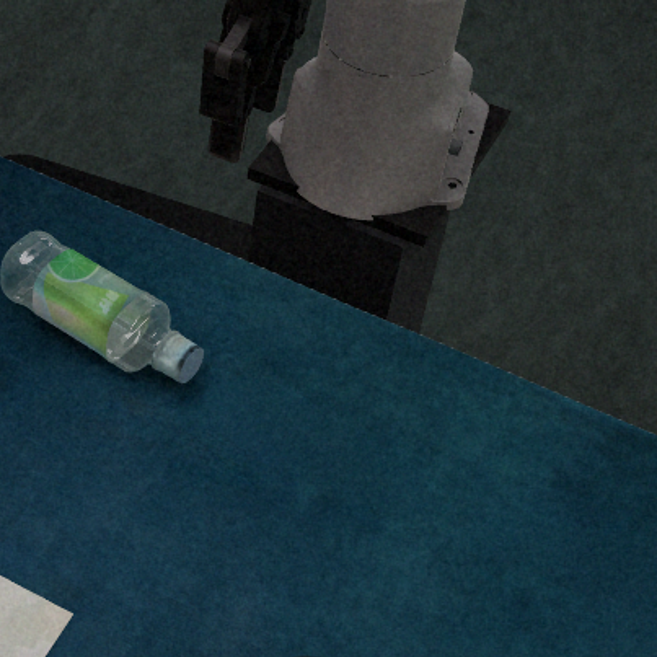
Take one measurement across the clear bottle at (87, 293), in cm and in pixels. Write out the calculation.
Actual size: about 6.0 cm
Edge pixels: (64, 332), (103, 267)
Apparent size = sqrt((103 - 64)^2 + (332 - 267)^2) = 76 px
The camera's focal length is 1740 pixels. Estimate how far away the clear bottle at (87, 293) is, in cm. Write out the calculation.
Depth = focal length * actual size / apparent size = 1740 * 6.0 / 76 = 137.4 cm
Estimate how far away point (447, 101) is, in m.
1.47
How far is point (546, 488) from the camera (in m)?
1.33
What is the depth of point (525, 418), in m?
1.37
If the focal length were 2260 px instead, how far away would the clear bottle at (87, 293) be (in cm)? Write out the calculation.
Depth = focal length * actual size / apparent size = 2260 * 6.0 / 76 = 178.4 cm
